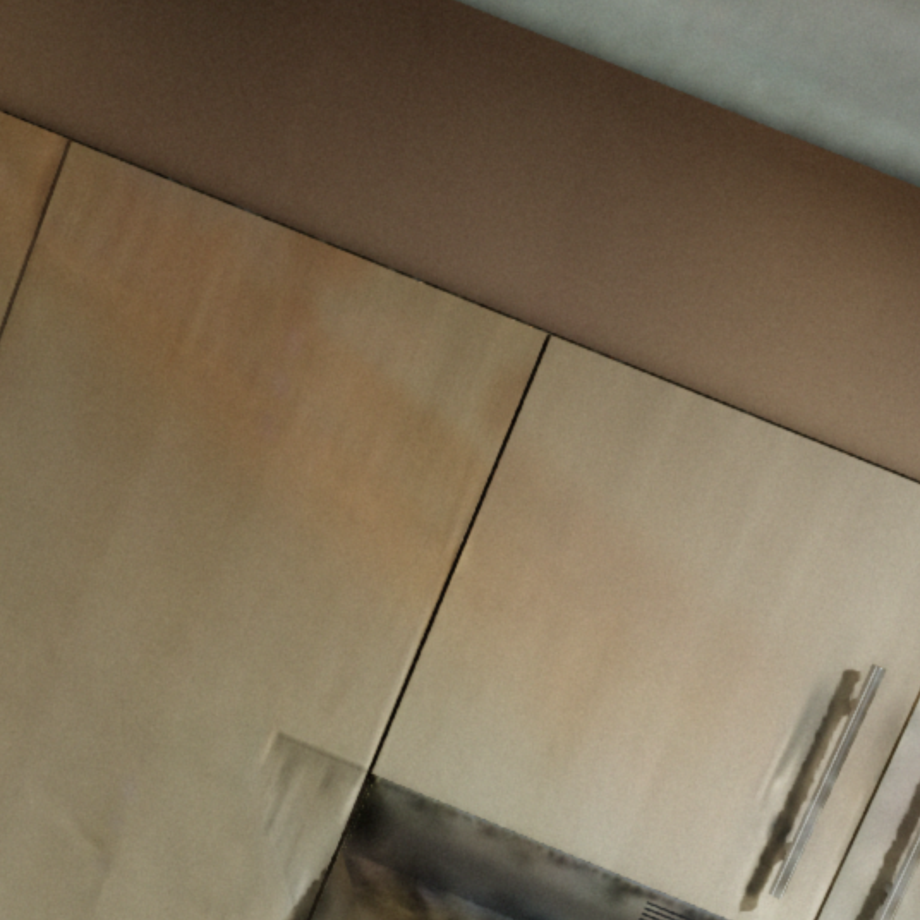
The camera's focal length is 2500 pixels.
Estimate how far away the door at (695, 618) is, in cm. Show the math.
Real size ≈ 38.1 cm
Edges: (595, 864), (774, 425)
Apparent size = √((774 - 595)² + (864 - 425)²) = 474 px
Depth = focal length × real size / apparent size = 2500 × 38.1 / 474 = 200.9 cm
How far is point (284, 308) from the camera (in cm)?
199.6
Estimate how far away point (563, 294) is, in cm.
198.5
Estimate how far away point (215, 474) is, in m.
2.03
